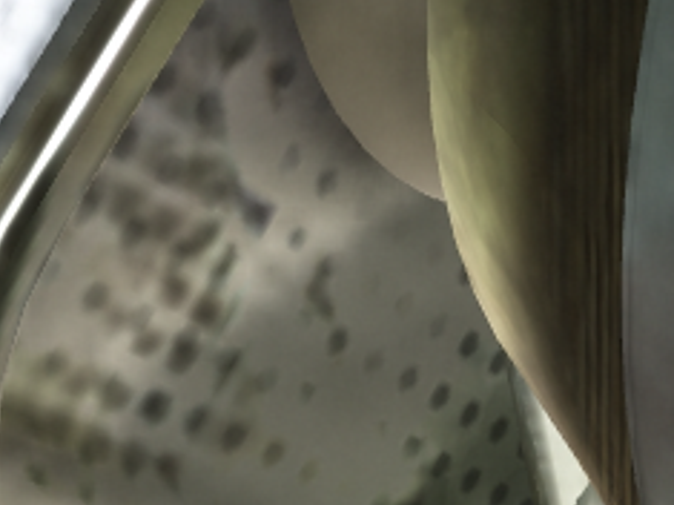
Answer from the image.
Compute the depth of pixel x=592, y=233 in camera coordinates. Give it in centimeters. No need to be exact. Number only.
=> 16
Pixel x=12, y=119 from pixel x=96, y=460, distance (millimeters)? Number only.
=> 84
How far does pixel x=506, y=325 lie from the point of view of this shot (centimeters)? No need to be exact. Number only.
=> 20
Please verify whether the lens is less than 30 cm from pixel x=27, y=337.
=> Yep
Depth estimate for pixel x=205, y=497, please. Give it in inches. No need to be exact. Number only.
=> 10
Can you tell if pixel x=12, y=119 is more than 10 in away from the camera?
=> Nope
